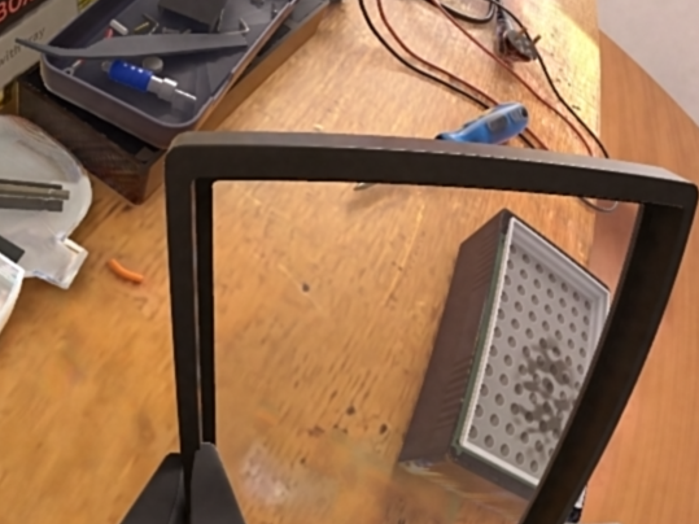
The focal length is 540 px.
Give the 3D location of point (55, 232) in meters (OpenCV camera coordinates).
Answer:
(-0.132, -0.015, 0.221)

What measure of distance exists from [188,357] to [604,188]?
0.229 ft

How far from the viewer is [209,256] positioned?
0.263 ft

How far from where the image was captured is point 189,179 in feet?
0.219

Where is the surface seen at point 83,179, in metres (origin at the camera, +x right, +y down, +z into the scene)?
(-0.122, -0.040, 0.230)

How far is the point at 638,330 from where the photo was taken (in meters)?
0.098

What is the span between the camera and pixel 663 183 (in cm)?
8.2

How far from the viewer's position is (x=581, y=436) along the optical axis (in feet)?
0.370

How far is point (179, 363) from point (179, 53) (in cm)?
21.3

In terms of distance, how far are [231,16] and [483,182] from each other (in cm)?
26.0

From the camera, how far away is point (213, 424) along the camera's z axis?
9.4 cm

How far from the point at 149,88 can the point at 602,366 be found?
21.8 centimetres

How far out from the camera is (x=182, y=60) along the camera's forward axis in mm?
255

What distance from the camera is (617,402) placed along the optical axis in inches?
4.02

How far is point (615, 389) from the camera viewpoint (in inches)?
4.06

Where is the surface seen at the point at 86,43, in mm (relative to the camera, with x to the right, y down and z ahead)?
(-126, -113, 234)
